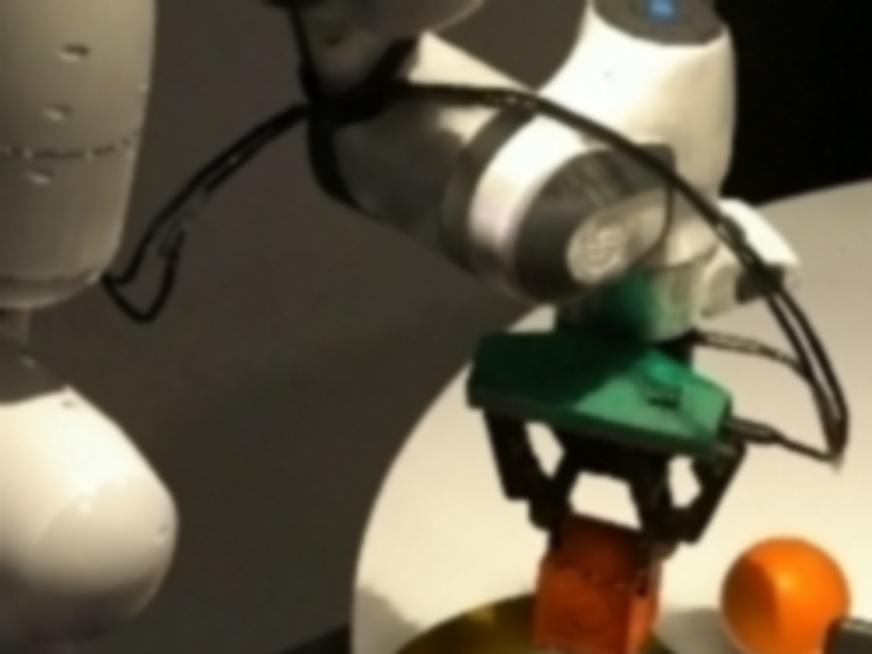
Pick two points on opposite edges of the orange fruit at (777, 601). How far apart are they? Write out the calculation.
Actual size ≈ 7.3 cm
Endpoints: (718, 601), (850, 601)
Size in pixels = 850 − 718 = 132 px
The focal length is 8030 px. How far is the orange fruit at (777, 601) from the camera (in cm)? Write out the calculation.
Distance = focal length × actual size / size in pixels = 8030 × 7.3 / 132 = 444.1 cm
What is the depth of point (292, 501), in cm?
553.7
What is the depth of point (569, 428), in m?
4.122
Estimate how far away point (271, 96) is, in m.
5.300
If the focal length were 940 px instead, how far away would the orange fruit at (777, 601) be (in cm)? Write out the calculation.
Distance = focal length × actual size / size in pixels = 940 × 7.3 / 132 = 52.0 cm
